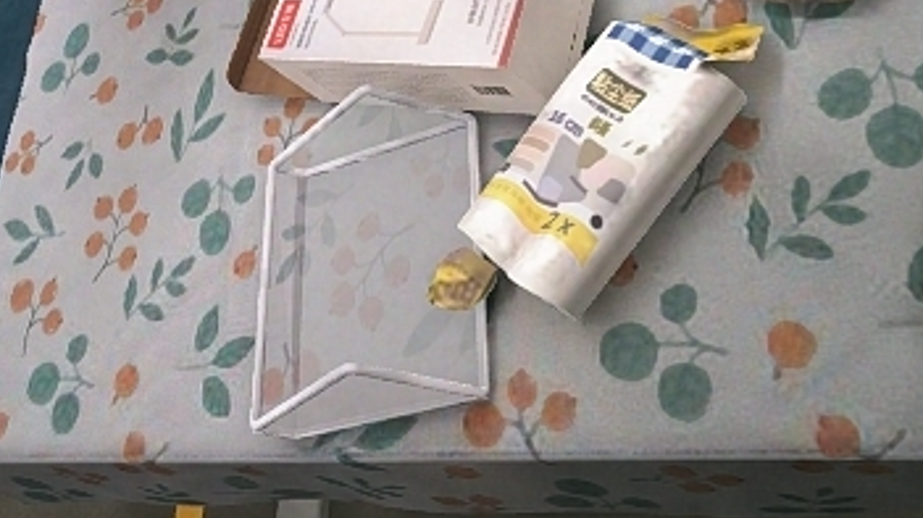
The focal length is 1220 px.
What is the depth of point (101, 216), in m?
1.010
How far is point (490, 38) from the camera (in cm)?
74.8
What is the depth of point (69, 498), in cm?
103.2
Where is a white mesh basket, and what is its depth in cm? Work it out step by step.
Pixel: (324, 253)
Edge pixels: (369, 84), (369, 423)
Apparent span = 423 - 84 = 339 px
Actual span ≈ 21.4 cm
Distance from the camera = focal length × actual span / apparent span = 1220 × 21.4 / 339 = 77.0 cm
